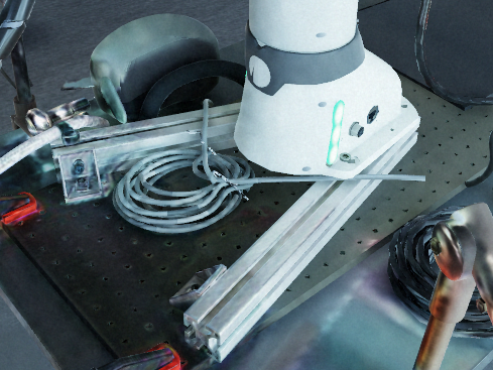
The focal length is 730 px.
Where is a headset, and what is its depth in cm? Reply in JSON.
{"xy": [155, 71], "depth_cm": 91.8}
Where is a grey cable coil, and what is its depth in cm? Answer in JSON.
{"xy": [163, 164], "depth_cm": 85.5}
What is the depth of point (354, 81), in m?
0.769
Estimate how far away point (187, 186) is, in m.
0.833
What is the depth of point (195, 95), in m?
0.990
